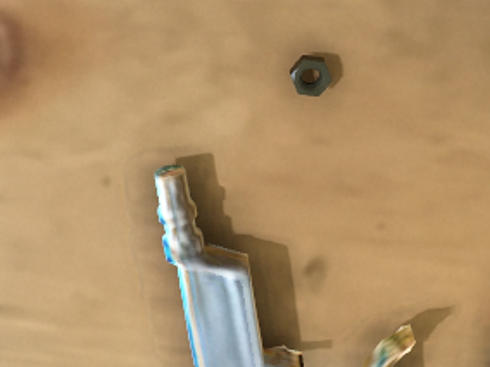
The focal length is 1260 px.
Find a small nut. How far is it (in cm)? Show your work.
Position in the image: (304, 66)
Endpoints: (303, 55), (318, 96)
Apparent span = √((318 - 303)² + (96 - 55)²) = 44 px
True span ≈ 1.2 cm
Depth = focal length × true span / apparent span = 1260 × 1.2 / 44 = 34.4 cm
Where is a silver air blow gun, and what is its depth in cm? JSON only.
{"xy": [218, 350], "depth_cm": 35.4}
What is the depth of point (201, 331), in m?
0.352
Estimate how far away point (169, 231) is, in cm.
34.5
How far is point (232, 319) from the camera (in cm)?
35.0
